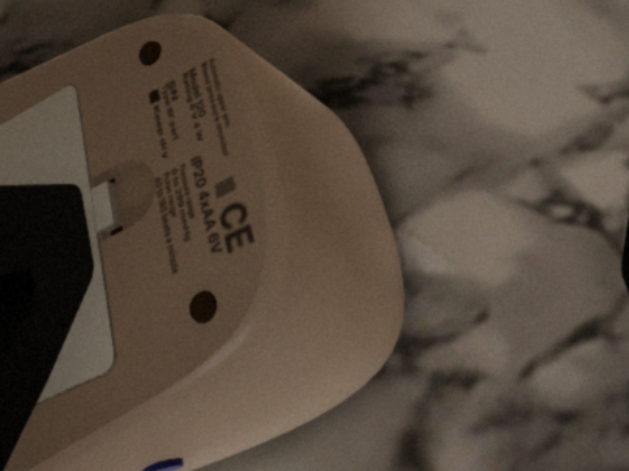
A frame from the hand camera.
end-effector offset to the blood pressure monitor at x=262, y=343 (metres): left: 0.018, down: 0.032, forward: 0.016
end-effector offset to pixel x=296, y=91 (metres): left: 0.018, up: 0.002, forward: 0.075
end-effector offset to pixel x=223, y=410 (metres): left: 0.028, down: 0.052, forward: 0.022
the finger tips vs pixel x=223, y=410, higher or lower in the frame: higher
